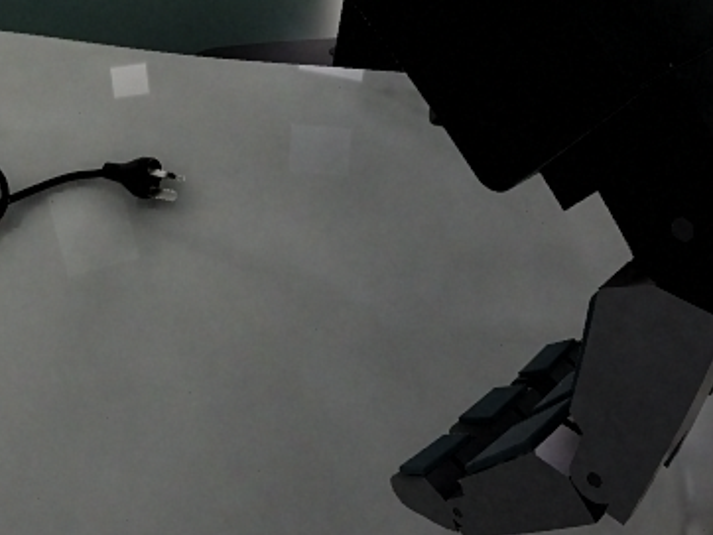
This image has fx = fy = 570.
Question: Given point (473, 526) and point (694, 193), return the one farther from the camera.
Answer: point (473, 526)

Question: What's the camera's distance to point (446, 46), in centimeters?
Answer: 8.8 cm

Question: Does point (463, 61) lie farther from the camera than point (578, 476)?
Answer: nope

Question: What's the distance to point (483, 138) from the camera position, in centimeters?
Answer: 9.1 cm

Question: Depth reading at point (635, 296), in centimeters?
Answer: 8.7 cm

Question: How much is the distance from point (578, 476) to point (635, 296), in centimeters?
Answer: 4.7 cm

